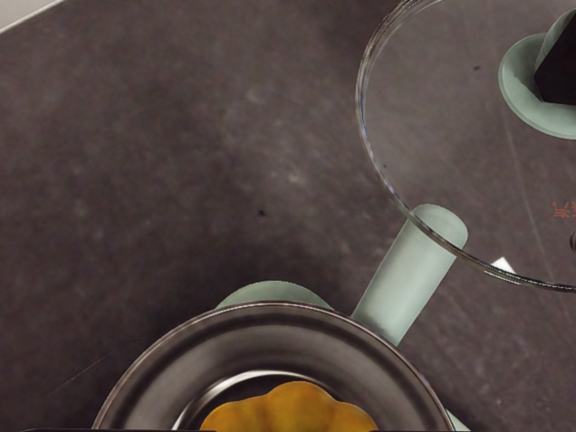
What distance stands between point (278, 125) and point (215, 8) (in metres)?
0.139

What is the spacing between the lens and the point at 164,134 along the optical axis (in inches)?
18.13

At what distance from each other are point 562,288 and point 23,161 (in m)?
0.402

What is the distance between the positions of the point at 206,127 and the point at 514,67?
0.287 metres

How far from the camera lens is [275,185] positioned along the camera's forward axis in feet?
1.448

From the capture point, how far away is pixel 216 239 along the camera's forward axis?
42.3 centimetres

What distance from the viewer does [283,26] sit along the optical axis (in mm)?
505

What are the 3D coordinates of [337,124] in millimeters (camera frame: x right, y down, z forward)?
(40, -74, 463)

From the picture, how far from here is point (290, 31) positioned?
0.503 metres

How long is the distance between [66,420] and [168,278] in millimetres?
114

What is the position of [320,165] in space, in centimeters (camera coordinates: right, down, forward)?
(2.5, -4.0, 44.8)

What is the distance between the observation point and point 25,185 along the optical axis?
0.442 m

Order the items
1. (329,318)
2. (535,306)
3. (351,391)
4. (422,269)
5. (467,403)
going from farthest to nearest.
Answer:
(535,306)
(467,403)
(351,391)
(422,269)
(329,318)

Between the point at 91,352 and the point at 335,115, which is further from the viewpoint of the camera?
the point at 335,115

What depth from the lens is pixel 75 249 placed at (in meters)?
0.420

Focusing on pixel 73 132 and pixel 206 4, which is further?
pixel 206 4

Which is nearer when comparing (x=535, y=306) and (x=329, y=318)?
(x=329, y=318)

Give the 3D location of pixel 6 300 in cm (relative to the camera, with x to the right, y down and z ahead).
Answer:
(-20.2, 6.1, 40.5)

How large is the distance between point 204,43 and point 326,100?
0.400 ft

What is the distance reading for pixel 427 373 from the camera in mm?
384

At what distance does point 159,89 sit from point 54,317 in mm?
204

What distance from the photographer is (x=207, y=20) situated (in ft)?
1.669

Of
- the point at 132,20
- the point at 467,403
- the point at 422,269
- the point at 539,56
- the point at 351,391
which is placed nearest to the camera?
the point at 539,56
